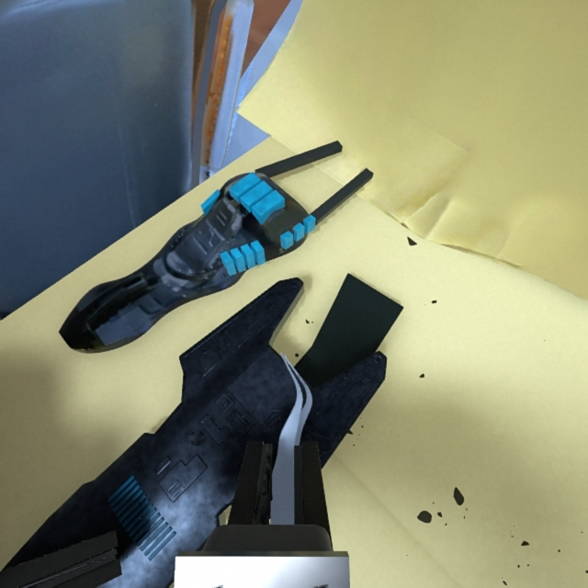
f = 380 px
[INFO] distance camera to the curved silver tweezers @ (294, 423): 16.8 centimetres
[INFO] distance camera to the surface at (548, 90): 23.2 centimetres
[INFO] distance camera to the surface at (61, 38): 40.5 centimetres
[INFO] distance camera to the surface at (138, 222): 42.0 centimetres
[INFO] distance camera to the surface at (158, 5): 43.6 centimetres
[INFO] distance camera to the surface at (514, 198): 27.1 centimetres
